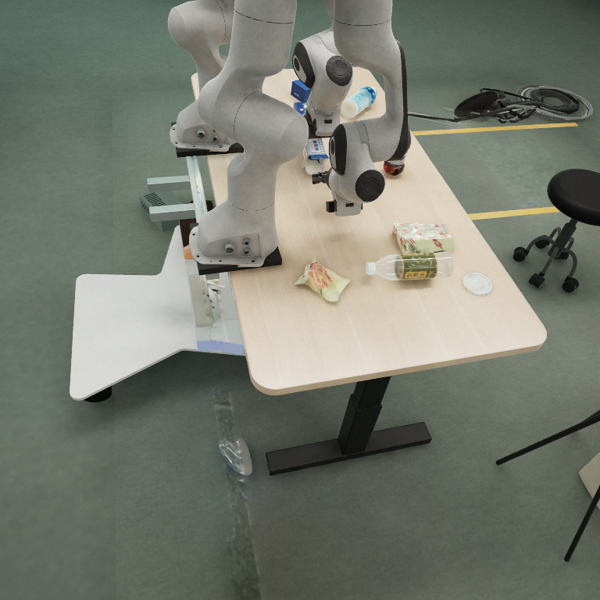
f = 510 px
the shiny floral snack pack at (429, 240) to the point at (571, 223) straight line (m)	1.15
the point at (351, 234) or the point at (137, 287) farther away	point at (137, 287)
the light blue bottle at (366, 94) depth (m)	1.77
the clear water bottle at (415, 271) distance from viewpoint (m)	1.22
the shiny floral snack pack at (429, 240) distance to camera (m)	1.31
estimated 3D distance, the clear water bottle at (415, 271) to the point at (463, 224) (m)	0.31
